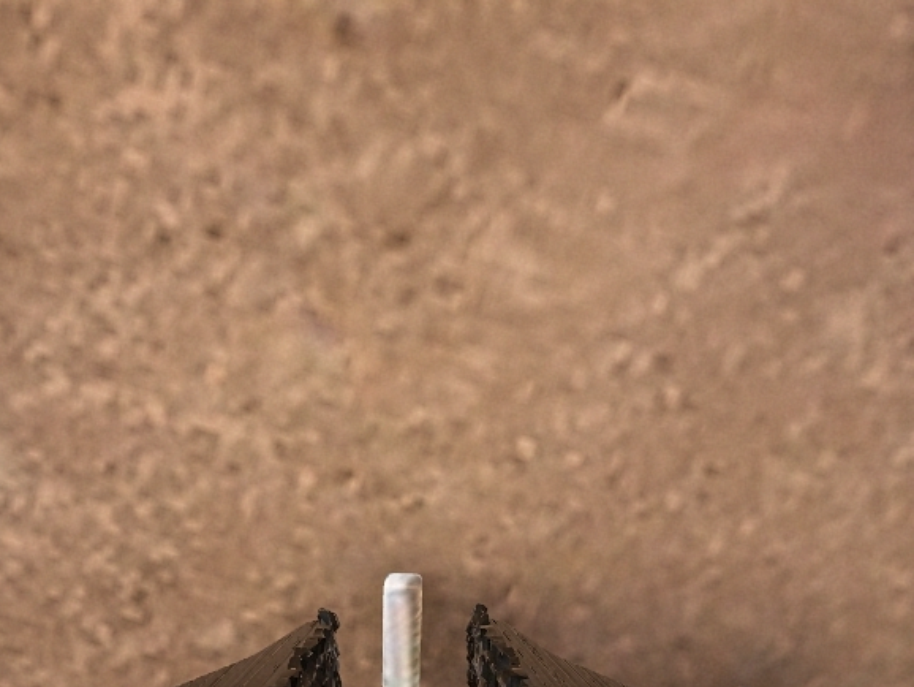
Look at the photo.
gap between jaw tips and point column 421, row 591? No need to be exact.

0.01 meters

From the fingertips, how would one move along the gripper's axes to arrive at point column 386, row 686? No need to be exact.

left by 0.00 meters / down by 0.01 meters / forward by 0.01 meters

